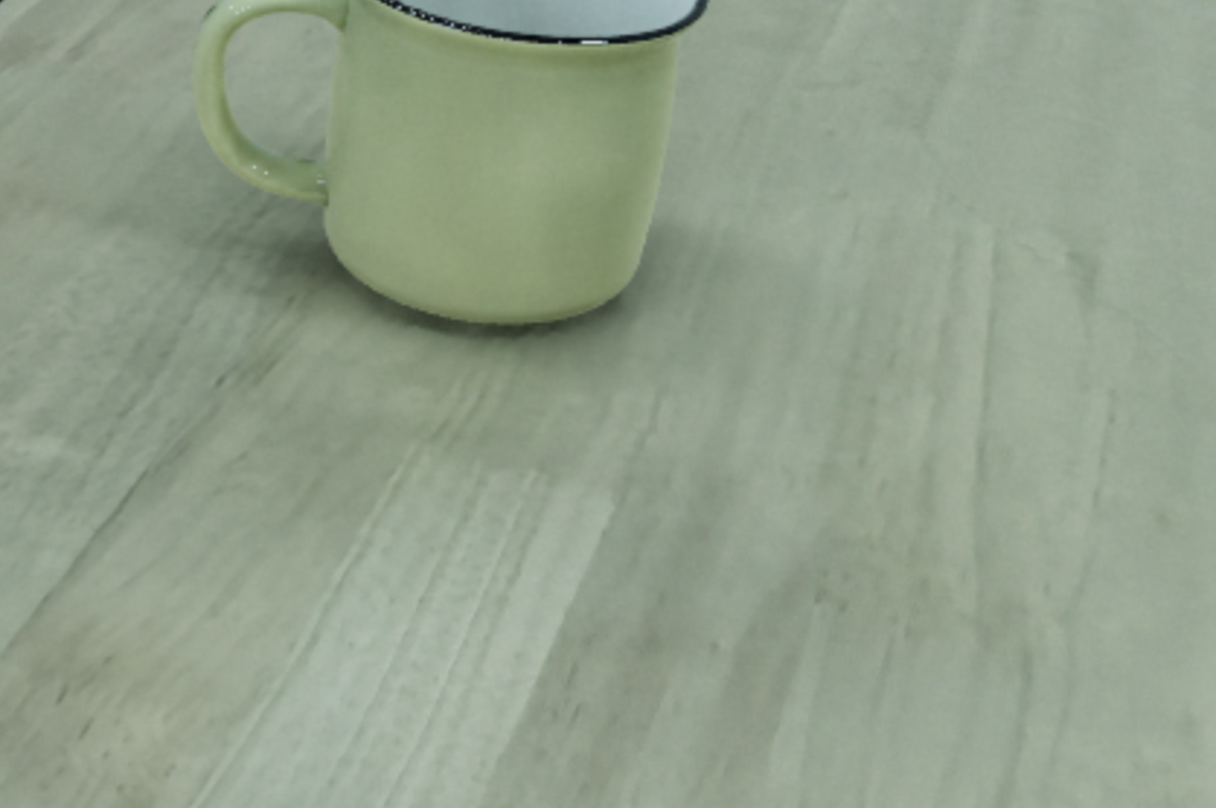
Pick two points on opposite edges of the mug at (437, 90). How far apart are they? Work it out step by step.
True size ≈ 12.0 cm
Edges: (198, 27), (666, 151)
Apparent size = √((666 - 198)² + (151 - 27)²) = 484 px
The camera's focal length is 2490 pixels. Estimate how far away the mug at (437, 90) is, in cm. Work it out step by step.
Distance from the camera = focal length × true size / apparent size = 2490 × 12.0 / 484 = 61.7 cm
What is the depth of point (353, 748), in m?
0.490
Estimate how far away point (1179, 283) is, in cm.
72.3
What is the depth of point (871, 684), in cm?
53.5
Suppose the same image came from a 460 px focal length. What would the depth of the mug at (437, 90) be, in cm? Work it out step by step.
Distance from the camera = focal length × true size / apparent size = 460 × 12.0 / 484 = 11.4 cm
